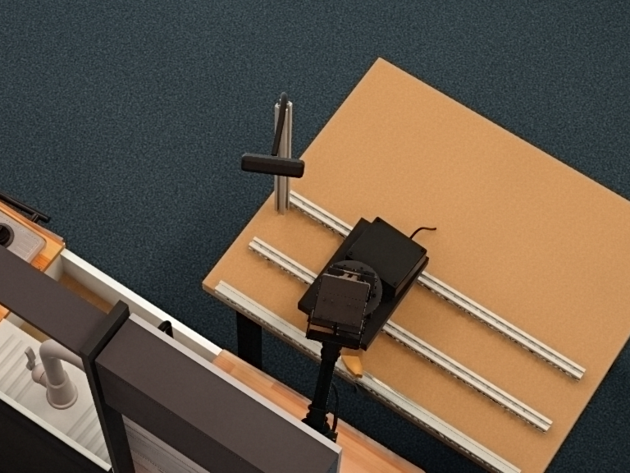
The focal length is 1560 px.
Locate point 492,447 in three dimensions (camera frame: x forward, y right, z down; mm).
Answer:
(2534, 288, 343)

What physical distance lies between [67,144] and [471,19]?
0.962 m

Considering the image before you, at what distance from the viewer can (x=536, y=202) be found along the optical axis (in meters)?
2.739

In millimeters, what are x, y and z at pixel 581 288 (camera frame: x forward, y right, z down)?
(2667, 455, 89)

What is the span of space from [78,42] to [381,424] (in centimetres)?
112.3

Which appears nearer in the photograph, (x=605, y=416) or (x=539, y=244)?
(x=539, y=244)

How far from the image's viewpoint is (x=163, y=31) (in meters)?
3.544

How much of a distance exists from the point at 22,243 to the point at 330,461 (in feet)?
3.039

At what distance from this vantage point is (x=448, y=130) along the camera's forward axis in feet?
9.188

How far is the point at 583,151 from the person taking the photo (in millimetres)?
3432

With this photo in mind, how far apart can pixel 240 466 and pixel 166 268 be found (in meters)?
1.331

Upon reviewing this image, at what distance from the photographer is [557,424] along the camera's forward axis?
100.59 inches

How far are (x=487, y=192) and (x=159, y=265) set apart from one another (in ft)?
2.751

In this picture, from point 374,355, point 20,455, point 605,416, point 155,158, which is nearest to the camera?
point 374,355

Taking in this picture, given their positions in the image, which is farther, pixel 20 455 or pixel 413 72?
pixel 413 72

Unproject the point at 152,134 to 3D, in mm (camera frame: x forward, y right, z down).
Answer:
(3423, -357, -224)

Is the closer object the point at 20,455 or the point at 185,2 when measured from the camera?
the point at 20,455

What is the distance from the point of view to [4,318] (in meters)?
2.624

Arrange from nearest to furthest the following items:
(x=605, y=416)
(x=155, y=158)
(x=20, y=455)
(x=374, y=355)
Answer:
(x=374, y=355), (x=20, y=455), (x=605, y=416), (x=155, y=158)

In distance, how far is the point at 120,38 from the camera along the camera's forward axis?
353.3 cm

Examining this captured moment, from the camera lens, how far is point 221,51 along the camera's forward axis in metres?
3.525

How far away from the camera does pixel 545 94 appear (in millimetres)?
3496

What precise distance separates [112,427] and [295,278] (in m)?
0.519
